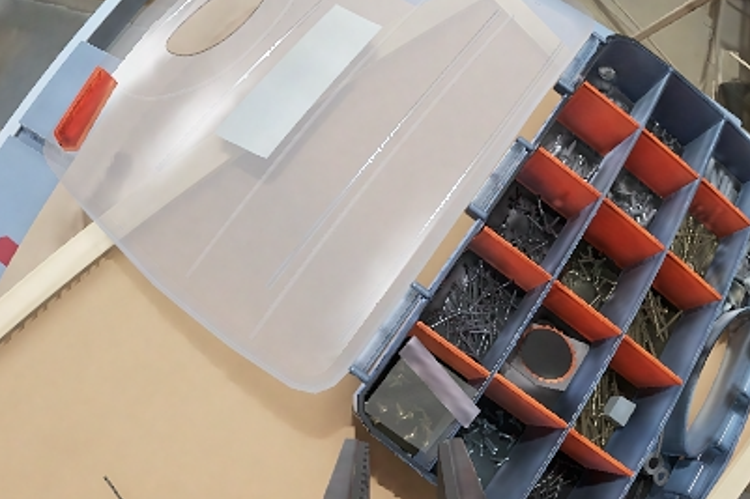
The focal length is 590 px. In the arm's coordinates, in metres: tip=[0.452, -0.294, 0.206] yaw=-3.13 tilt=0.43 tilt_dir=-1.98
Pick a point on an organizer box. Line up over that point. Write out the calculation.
Organizer box: pixel (365, 28)
Going straight down, the gripper lands at: (353, 443)
Error right in the picture ≈ 0.001 m
Error up in the picture ≈ 0.247 m
Picture right, in the arm's axes = (cos(yaw), sin(yaw)) = (cos(-3.13), sin(-3.13)) = (-1.000, -0.012)
Picture up, in the arm's axes = (-sin(yaw), cos(yaw)) = (0.012, -1.000)
Move = error right * picture right + error up * picture up = 0.001 * (-1.000, -0.012) + 0.247 * (0.012, -1.000) = (0.002, -0.247) m
Goal = tip + move = (0.452, -0.294) + (0.002, -0.247) = (0.454, -0.541) m
Length of the move = sqrt(0.002^2 + (-0.247)^2) = 0.247 m
Lined up to begin with (within 0.02 m)? 0.247 >= 0.02, so no
